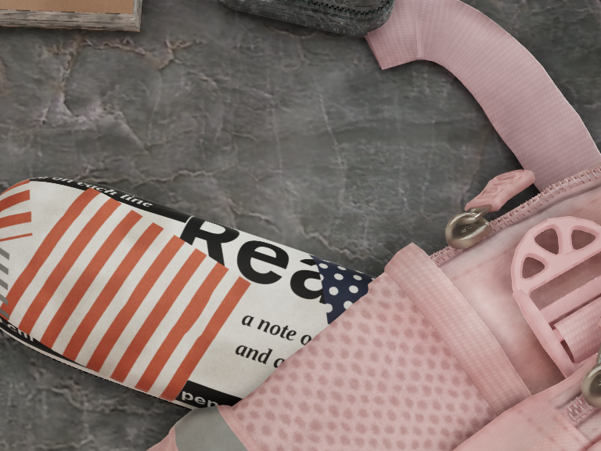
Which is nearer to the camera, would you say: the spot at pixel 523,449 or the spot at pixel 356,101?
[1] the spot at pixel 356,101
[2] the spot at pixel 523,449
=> [2] the spot at pixel 523,449
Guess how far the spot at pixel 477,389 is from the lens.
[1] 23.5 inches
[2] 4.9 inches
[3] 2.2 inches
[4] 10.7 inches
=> [4] 10.7 inches
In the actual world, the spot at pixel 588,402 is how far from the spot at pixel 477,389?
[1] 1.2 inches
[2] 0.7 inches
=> [1] 1.2 inches
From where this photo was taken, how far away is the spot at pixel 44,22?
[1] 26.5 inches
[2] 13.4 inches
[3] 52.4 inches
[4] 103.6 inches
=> [2] 13.4 inches
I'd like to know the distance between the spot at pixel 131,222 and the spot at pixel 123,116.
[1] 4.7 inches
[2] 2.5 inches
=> [2] 2.5 inches
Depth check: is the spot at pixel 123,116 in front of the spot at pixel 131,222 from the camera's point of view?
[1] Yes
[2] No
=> [2] No
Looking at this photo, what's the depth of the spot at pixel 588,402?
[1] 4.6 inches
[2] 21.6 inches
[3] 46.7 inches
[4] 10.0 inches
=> [4] 10.0 inches
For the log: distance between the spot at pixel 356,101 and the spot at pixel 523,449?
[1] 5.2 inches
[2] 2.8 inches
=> [1] 5.2 inches
